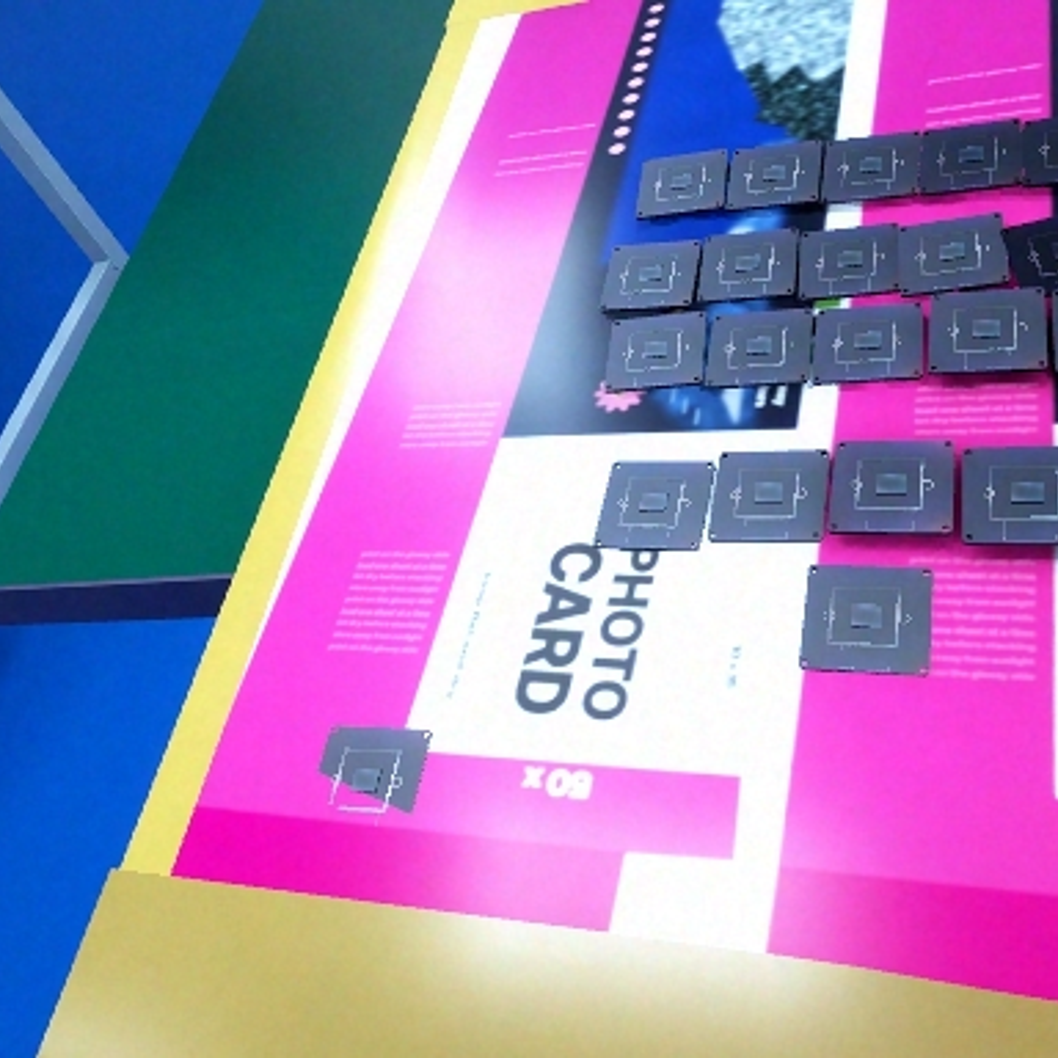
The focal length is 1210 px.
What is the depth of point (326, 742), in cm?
39.8
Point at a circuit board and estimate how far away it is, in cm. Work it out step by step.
Position in the image: (888, 624)
Opposite edges: (804, 616), (931, 622)
Size in pixels = √((931 − 804)² + (622 − 616)²) = 127 px
True size ≈ 3.6 cm
Depth = focal length × true size / size in pixels = 1210 × 3.6 / 127 = 34.3 cm
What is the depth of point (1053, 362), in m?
0.405
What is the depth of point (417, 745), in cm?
38.7
